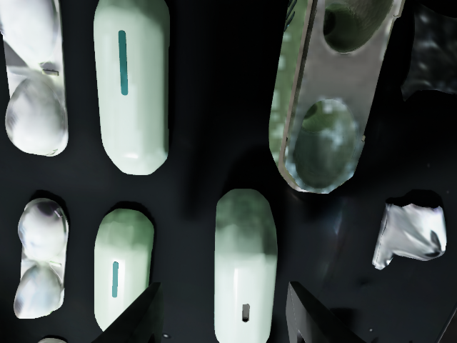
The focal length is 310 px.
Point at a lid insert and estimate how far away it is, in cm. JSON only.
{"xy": [26, 73], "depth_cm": 9.8}
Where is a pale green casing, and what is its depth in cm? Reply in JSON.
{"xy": [132, 65], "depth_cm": 8.5}
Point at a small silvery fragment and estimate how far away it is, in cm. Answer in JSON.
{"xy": [396, 237], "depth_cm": 11.9}
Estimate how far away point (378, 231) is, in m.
0.124
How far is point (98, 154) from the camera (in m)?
0.110
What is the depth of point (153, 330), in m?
0.087
